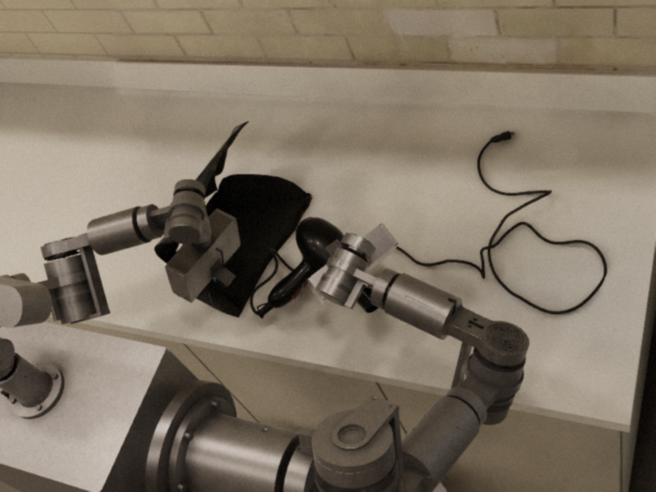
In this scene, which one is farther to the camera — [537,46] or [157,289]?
[157,289]

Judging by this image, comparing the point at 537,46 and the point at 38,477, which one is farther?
the point at 537,46

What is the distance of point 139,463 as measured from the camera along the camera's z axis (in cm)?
91.5

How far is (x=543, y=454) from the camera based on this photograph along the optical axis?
1.59m

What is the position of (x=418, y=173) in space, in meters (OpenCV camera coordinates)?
(0.184, -0.146, 1.652)

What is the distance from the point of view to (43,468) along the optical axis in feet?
2.93

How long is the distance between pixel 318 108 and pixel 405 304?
84.3 cm

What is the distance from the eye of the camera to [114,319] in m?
1.67

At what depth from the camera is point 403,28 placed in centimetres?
160.4

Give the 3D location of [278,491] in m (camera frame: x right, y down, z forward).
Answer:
(-0.053, 0.266, 0.882)

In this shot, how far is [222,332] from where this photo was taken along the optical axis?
62.08 inches

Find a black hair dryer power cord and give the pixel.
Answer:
[504, 137]

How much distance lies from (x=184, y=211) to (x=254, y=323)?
36.4 centimetres

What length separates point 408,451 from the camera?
0.95 meters

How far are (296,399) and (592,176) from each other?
78.7 cm

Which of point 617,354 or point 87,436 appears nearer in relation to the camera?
point 87,436

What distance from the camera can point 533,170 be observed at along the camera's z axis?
1.57 m

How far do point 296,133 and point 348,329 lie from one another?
52.3cm
